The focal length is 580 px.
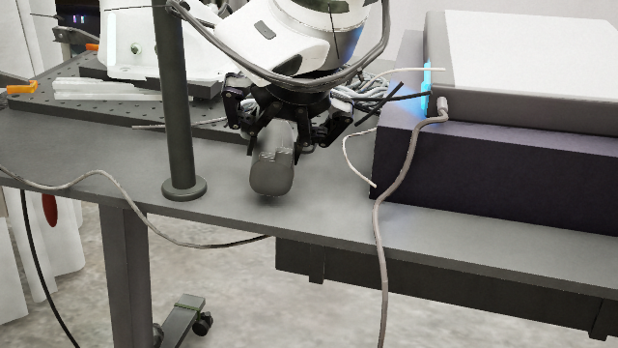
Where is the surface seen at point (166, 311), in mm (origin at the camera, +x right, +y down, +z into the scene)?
(-398, 384, 1622)

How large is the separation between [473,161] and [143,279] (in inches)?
30.54

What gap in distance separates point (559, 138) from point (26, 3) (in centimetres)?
126.3

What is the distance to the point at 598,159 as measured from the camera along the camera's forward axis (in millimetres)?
580

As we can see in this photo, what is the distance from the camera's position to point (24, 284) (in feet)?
5.516

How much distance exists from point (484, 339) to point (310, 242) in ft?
3.869

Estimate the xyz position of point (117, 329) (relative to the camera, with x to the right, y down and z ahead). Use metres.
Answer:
(-0.384, 0.311, 1.164)

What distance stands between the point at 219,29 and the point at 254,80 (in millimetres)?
53

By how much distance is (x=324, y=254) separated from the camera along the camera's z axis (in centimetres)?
76.4

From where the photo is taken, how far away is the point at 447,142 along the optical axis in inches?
23.90

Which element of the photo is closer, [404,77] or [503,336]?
[404,77]

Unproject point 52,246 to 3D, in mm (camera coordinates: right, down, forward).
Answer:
(-726, 204, 1645)

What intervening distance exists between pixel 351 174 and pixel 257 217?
14.8 centimetres

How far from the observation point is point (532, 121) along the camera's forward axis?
61.4 cm

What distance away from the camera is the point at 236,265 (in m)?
1.823

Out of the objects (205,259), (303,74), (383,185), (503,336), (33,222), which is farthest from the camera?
(205,259)

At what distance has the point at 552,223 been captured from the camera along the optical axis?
624 millimetres

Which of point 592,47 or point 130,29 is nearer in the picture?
point 592,47

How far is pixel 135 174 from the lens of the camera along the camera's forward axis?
68.8cm

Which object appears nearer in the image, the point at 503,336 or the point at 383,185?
the point at 383,185

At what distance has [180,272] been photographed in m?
1.776

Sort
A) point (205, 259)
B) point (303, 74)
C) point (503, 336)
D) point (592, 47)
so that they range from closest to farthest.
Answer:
point (303, 74)
point (592, 47)
point (503, 336)
point (205, 259)

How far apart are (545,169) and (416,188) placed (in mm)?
133
